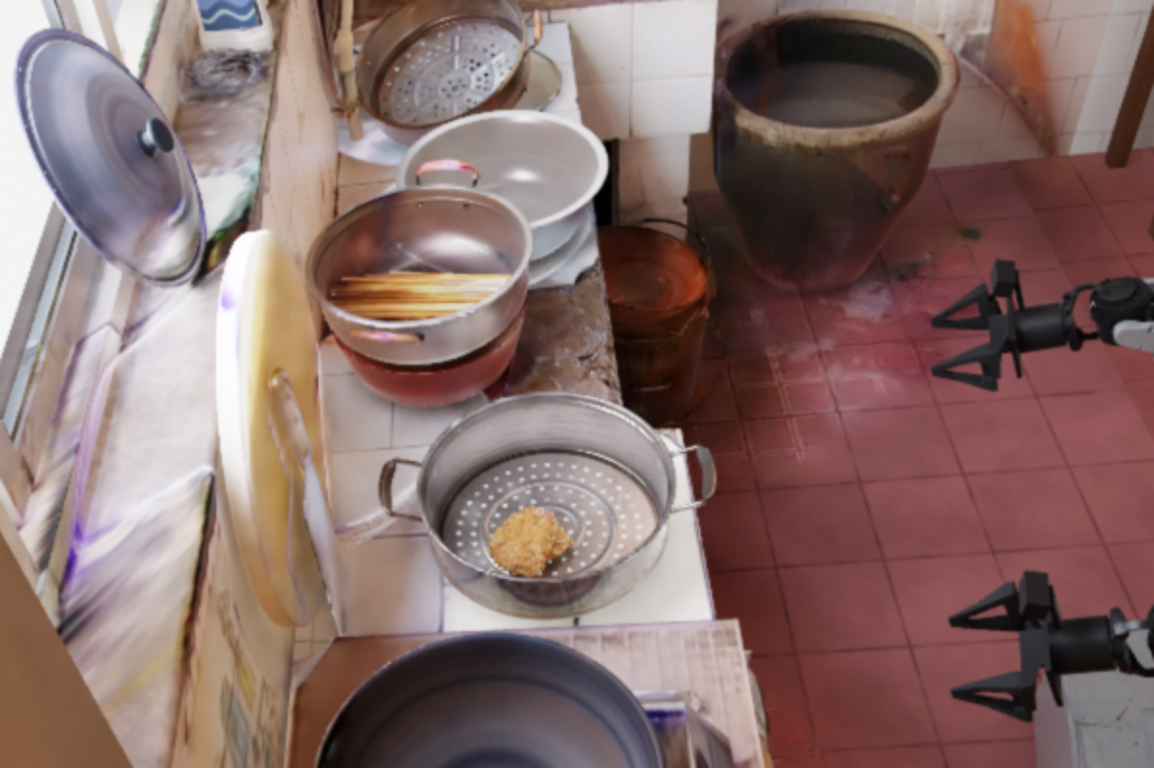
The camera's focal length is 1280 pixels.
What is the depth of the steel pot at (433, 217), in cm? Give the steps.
Physical size ~ 29.2 cm
Edges: (330, 327), (523, 214)
Apparent size = sqrt((523 - 330)**2 + (327 - 214)**2) = 224 px
Distance from the camera = focal length * physical size / apparent size = 1280 * 29.2 / 224 = 166.9 cm
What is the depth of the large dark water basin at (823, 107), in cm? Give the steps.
Physical size ~ 60.5 cm
Edges: (836, 8), (836, 287)
Apparent size = 287 - 8 = 279 px
Distance from the camera = focal length * physical size / apparent size = 1280 * 60.5 / 279 = 277.6 cm
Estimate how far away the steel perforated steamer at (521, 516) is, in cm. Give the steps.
Physical size ~ 30.7 cm
Edges: (449, 582), (634, 413)
Apparent size = sqrt((634 - 449)**2 + (582 - 413)**2) = 251 px
Distance from the camera = focal length * physical size / apparent size = 1280 * 30.7 / 251 = 156.6 cm
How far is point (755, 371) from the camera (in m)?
2.787
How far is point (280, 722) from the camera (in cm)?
137.9
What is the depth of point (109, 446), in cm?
120.8
